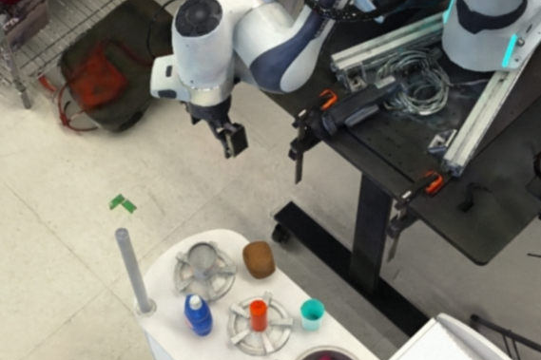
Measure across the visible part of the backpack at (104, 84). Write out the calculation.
Actual size ~ 35.0 cm
Edge pixels: (101, 129), (111, 10)
Size in pixels = sqrt((111 - 101)**2 + (129 - 10)**2) = 119 px
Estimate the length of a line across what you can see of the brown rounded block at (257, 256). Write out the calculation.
Actual size ~ 8.0 cm
Edge pixels: (252, 242), (266, 277)
Size in pixels = sqrt((266 - 252)**2 + (277 - 242)**2) = 38 px
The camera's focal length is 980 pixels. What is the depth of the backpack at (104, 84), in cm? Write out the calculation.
Distance from the camera = focal length * actual size / size in pixels = 980 * 35.0 / 119 = 288.2 cm
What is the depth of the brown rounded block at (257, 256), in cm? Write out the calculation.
Distance from the camera = focal length * actual size / size in pixels = 980 * 8.0 / 38 = 206.3 cm
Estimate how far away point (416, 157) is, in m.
1.82
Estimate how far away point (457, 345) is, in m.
1.58
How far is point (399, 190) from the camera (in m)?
1.81
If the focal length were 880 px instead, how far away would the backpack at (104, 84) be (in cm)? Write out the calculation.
Distance from the camera = focal length * actual size / size in pixels = 880 * 35.0 / 119 = 258.8 cm
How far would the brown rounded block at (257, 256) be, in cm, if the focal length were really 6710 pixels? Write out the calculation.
Distance from the camera = focal length * actual size / size in pixels = 6710 * 8.0 / 38 = 1412.6 cm
